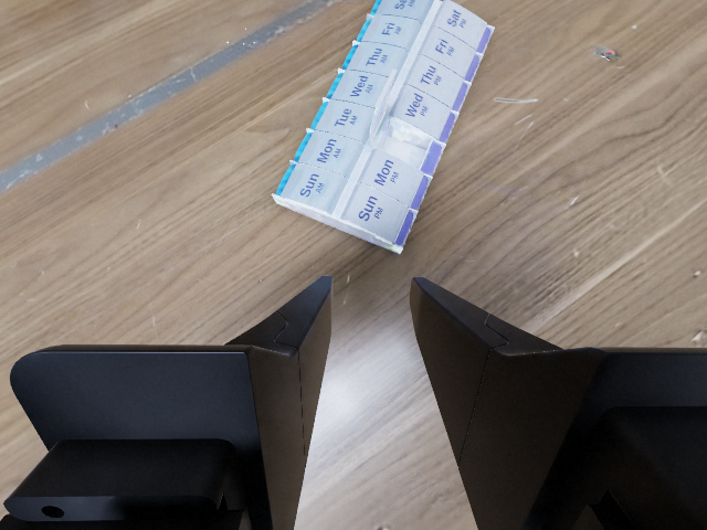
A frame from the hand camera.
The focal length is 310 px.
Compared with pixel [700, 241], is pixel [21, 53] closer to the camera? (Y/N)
N
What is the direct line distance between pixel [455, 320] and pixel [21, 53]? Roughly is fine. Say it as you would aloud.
forty-six centimetres
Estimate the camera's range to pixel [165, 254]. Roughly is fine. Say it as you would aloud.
twenty-five centimetres
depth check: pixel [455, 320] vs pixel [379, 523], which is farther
pixel [379, 523]
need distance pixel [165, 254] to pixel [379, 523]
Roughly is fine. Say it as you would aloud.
twenty-six centimetres
